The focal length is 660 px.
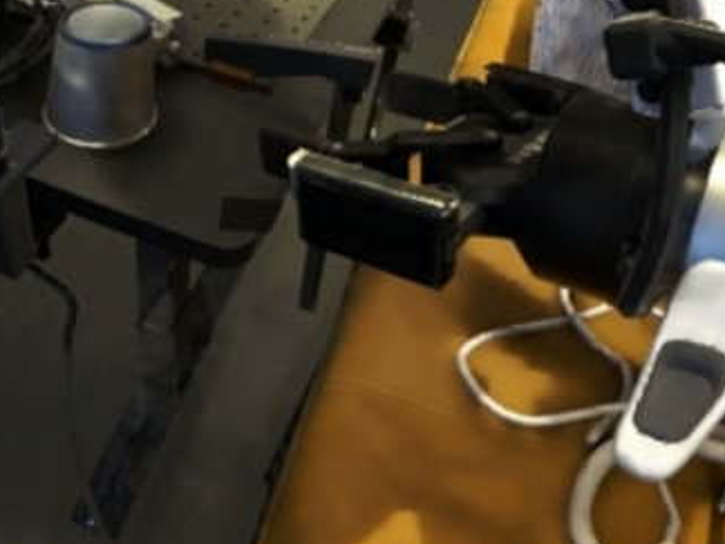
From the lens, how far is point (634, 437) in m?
0.18

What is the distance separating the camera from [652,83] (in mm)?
116

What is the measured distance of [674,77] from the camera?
11.0 cm

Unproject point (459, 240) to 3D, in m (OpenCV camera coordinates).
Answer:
(0.032, -0.010, 0.211)

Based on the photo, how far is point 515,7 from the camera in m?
0.78

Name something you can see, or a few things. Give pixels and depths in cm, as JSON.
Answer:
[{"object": "metallic cup", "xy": [99, 70], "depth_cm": 33.2}, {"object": "long white cord", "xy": [497, 410], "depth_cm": 37.9}]

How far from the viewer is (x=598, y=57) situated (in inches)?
17.62

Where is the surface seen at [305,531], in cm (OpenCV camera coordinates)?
(-2.9, 12.6, 30.3)

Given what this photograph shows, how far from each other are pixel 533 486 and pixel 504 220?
0.20 m

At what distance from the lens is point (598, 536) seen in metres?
0.34

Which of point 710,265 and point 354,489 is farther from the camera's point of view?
point 354,489

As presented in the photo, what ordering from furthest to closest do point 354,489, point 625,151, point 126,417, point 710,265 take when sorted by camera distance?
1. point 126,417
2. point 354,489
3. point 625,151
4. point 710,265

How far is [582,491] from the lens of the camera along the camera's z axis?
1.124ft

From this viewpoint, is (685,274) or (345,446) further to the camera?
(345,446)

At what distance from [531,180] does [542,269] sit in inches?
1.32

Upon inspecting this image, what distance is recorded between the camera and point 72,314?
17.80 inches

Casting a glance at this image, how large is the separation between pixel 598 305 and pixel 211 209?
0.897 ft

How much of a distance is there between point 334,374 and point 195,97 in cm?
20.4
